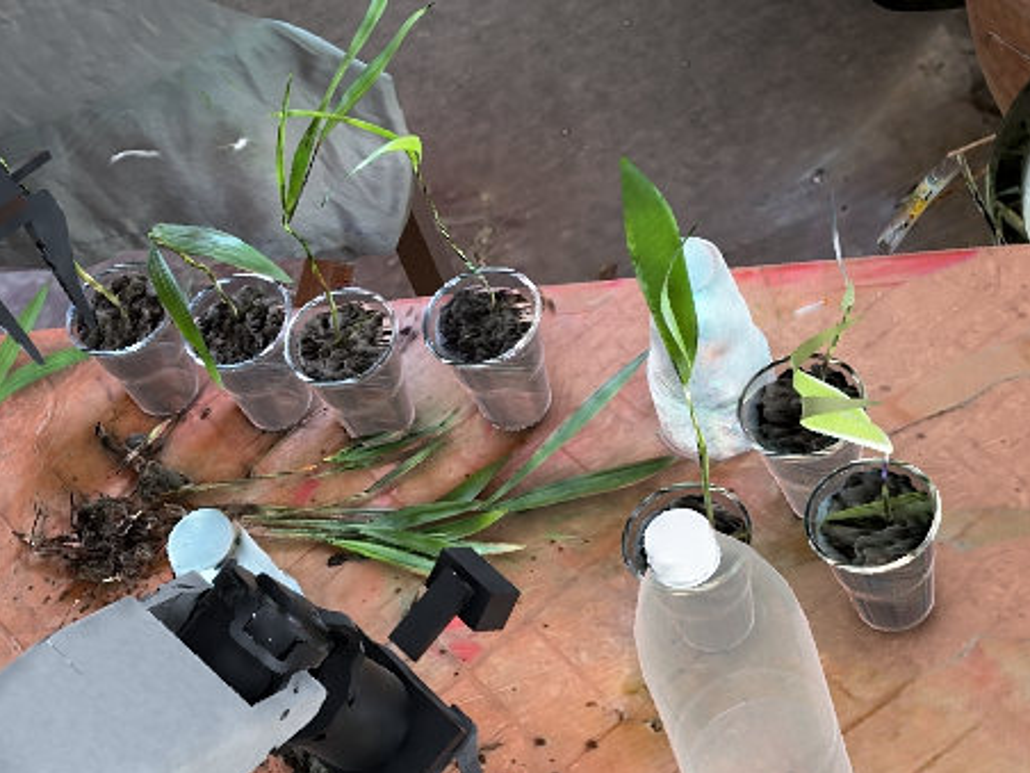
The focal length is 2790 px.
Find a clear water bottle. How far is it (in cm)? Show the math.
Position in the image: (702, 664)
Edges: (672, 745), (827, 687)
Span in pixels = √((827 - 672)² + (745 - 687)²) = 165 px
True span ≈ 8.0 cm
Depth = focal length · true span / span in pixels = 2790 · 8.0 / 165 = 135.3 cm
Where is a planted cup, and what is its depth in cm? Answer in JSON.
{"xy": [878, 557], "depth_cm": 149.3}
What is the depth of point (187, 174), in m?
1.969
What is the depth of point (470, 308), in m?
1.683
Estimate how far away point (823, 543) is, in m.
1.509
